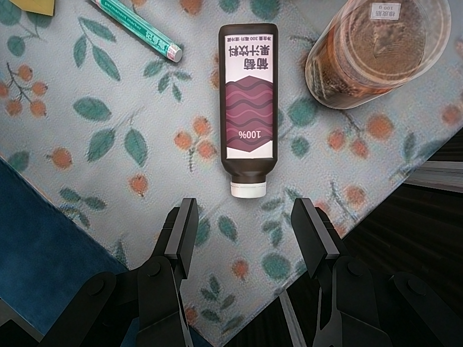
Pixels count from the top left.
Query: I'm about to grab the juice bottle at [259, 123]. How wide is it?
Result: about 2.1 in
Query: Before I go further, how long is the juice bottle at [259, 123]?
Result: about 5.6 in
